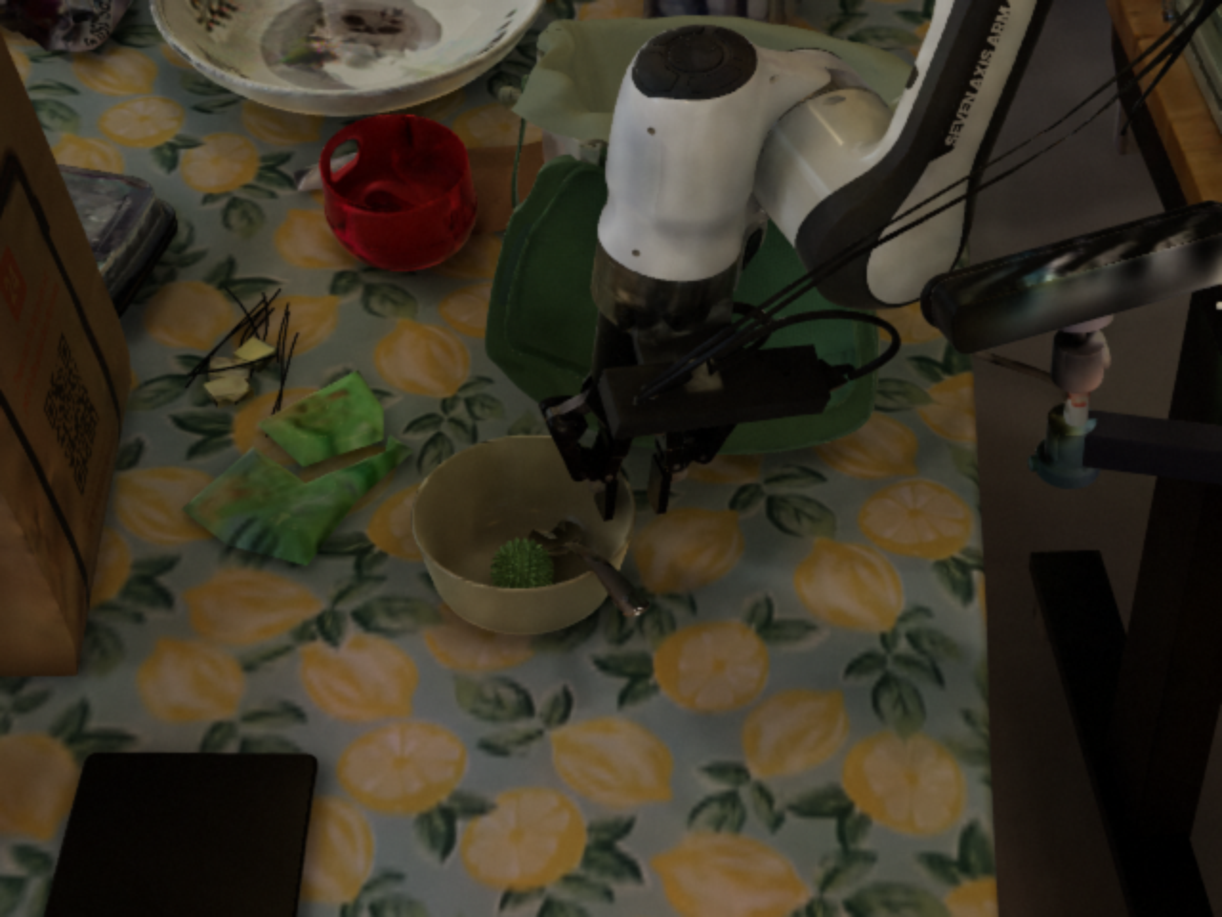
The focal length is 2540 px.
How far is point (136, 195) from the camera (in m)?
1.904
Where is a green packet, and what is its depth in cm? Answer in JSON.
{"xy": [273, 514], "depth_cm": 172.7}
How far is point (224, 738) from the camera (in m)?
1.605
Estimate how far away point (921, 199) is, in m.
1.428
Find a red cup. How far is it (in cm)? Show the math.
Pixel: (400, 205)
Endpoints: (324, 201), (473, 183)
Span in the image = sqrt((473 - 324)^2 + (201 - 183)^2) = 150 px
Physical span ≈ 11.3 cm
Depth = focal length * physical span / span in the image = 2540 * 11.3 / 150 = 191.3 cm
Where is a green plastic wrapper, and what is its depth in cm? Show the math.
Pixel: (327, 425)
Endpoints: (284, 449), (377, 400)
Span in the image = sqrt((377 - 284)^2 + (449 - 400)^2) = 105 px
Physical span ≈ 7.8 cm
Depth = focal length * physical span / span in the image = 2540 * 7.8 / 105 = 188.7 cm
